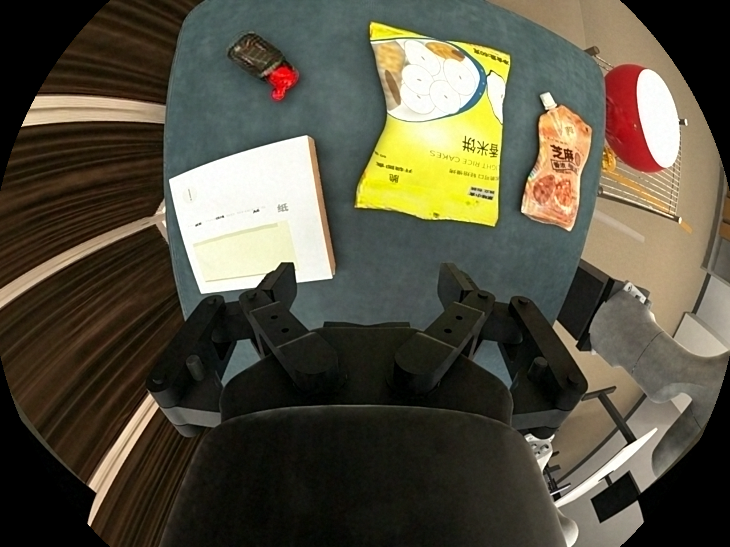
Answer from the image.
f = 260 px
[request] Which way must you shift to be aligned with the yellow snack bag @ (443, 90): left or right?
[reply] right
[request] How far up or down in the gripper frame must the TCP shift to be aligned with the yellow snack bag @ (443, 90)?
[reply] up: 152 mm
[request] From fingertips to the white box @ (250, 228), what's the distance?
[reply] 207 mm
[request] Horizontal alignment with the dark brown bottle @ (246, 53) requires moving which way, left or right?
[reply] left
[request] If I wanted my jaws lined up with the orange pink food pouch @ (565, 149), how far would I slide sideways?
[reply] right: 275 mm
